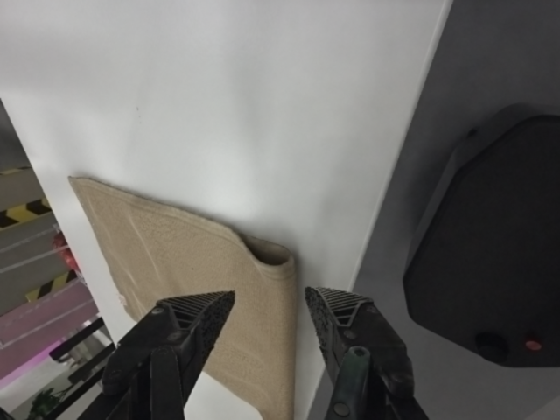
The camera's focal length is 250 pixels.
<question>What's the spatial distance between the surface at 289,60 and the surface at 465,151, in centimetres?</question>
<answer>The distance is about 61.8 cm.</answer>
<question>If I'm looking through this camera, how far away is the surface at 465,151, in centimetres?</question>
<answer>Estimated at 59.1 cm.</answer>
<question>The surface at 322,145 and the surface at 164,304: which is further from the camera?</question>
<answer>I'd go with the surface at 322,145.</answer>
